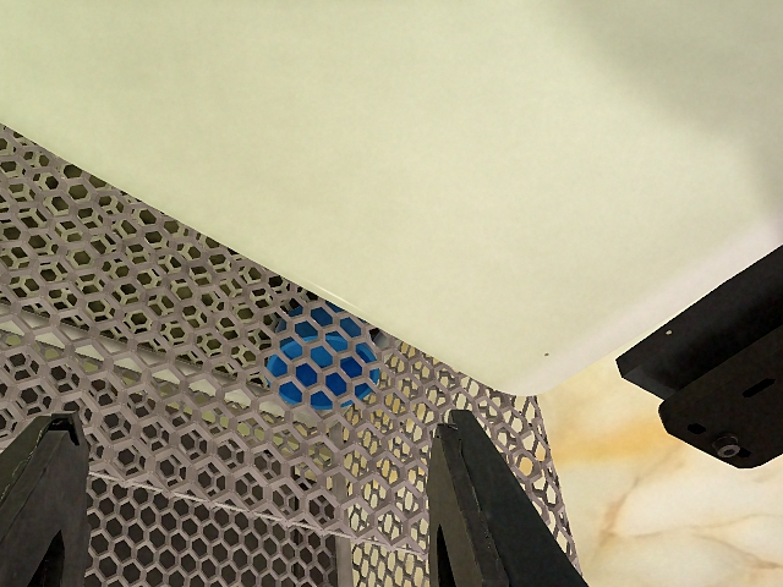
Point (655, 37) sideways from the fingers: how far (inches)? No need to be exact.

right by 4

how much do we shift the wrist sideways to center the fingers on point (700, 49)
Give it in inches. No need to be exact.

right by 4

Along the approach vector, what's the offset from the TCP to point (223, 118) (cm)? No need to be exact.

13

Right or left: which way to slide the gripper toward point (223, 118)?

left

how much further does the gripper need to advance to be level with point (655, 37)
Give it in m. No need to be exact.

0.13

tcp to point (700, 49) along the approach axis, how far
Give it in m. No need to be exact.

0.13

